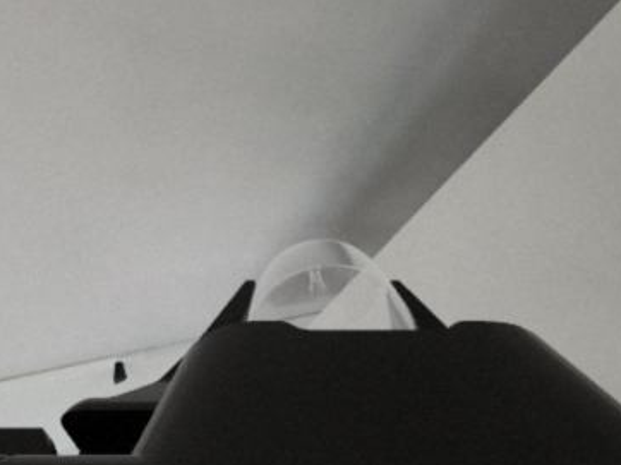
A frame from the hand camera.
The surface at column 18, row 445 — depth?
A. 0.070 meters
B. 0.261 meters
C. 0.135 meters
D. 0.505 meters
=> A.
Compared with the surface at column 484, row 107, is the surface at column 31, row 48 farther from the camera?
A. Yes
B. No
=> B.
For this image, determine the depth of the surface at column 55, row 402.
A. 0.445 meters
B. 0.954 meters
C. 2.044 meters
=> B.
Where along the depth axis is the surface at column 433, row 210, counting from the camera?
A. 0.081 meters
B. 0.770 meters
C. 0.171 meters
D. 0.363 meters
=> D.
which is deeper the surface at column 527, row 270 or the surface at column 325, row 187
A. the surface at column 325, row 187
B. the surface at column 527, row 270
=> A.
